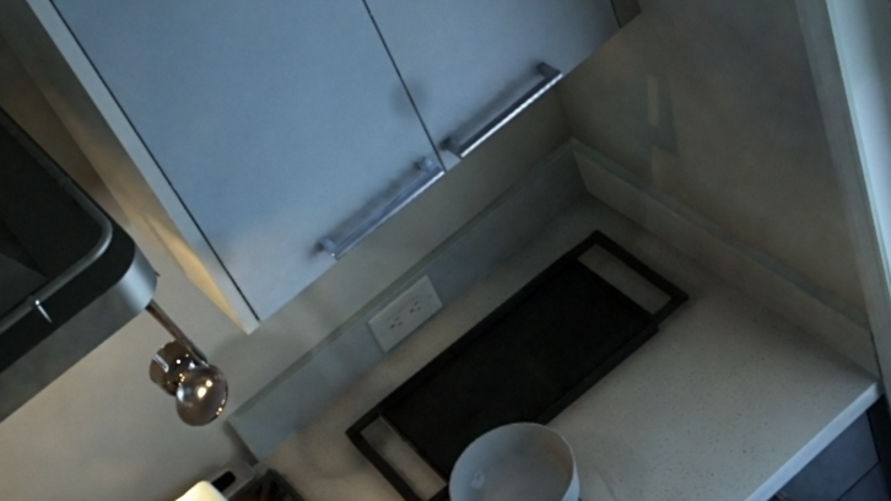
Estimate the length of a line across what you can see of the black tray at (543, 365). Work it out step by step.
True span ≈ 52.2 cm
Edges: (383, 477), (647, 265)
Span in pixels = √((647 − 383)² + (477 − 265)²) = 339 px
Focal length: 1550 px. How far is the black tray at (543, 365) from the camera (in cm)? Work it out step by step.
Distance = focal length × true span / span in pixels = 1550 × 52.2 / 339 = 238.7 cm
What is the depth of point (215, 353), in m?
2.317
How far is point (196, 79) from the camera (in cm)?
169.6
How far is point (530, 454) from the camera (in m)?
2.191
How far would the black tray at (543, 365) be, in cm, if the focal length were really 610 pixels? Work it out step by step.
Distance = focal length × true span / span in pixels = 610 × 52.2 / 339 = 93.9 cm
